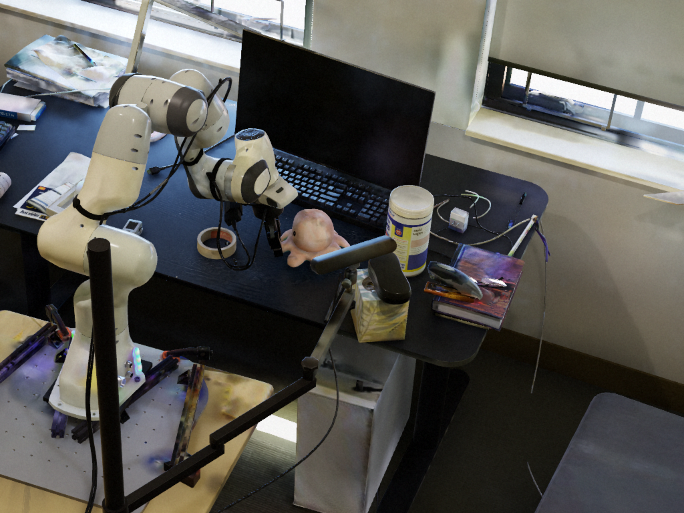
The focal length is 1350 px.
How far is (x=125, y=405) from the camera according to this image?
9.412ft

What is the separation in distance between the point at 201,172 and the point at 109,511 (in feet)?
3.417

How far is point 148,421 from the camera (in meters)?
2.871

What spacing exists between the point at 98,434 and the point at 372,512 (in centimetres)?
109.1

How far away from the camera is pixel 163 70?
162.32 inches

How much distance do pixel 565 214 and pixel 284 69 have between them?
95.0cm

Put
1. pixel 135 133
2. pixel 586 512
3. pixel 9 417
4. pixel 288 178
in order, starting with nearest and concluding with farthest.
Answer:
pixel 135 133 → pixel 9 417 → pixel 586 512 → pixel 288 178

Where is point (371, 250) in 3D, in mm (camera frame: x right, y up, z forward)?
(57, 12, 2639)

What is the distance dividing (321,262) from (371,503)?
125.8 cm

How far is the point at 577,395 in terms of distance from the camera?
4102 mm

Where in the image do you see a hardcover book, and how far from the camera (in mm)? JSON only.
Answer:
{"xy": [495, 317], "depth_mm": 3173}

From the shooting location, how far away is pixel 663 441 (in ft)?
11.014

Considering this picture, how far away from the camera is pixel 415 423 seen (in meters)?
3.815

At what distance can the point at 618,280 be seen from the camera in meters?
3.901

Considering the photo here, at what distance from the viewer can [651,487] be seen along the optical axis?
3.231m

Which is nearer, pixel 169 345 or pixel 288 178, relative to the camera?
pixel 288 178

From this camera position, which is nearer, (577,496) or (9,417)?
(9,417)

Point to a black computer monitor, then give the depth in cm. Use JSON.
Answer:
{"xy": [329, 129], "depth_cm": 347.1}

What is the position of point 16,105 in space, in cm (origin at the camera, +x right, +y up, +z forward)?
(-91.5, 42.3, 378.6)
